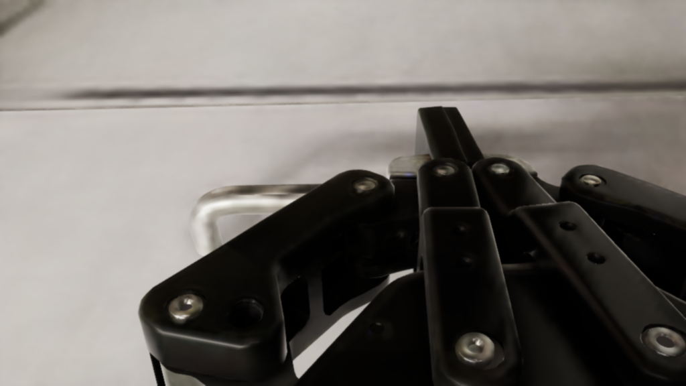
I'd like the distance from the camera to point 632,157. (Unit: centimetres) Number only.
21.8
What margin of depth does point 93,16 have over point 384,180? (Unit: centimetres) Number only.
17.0
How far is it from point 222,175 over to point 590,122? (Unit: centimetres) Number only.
14.7
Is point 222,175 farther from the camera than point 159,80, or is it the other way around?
point 159,80
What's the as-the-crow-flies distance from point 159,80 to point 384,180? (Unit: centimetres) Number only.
16.8
